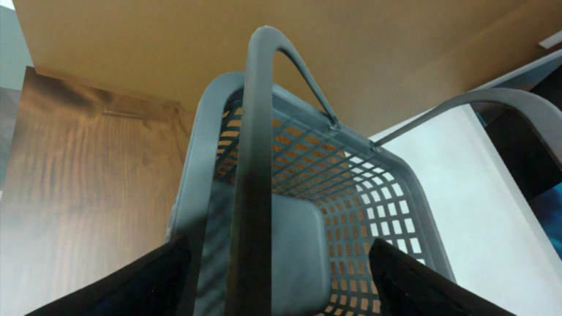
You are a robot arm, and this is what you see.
the grey plastic basket at column 251, row 254 depth from viewpoint = 68 mm
closer to camera (the spot at column 174, row 257 vs the spot at column 155, row 59) = The spot at column 174, row 257
the grey plastic basket at column 251, row 254–the spot at column 202, row 74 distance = 371 mm
the spot at column 290, row 113 to the spot at column 155, row 59 straight line = 247 mm
closest to lens, the spot at column 282, row 9 or the spot at column 290, row 113 = The spot at column 290, row 113
depth difference (the spot at column 202, row 74 farther than the spot at column 312, row 145) = 59 mm
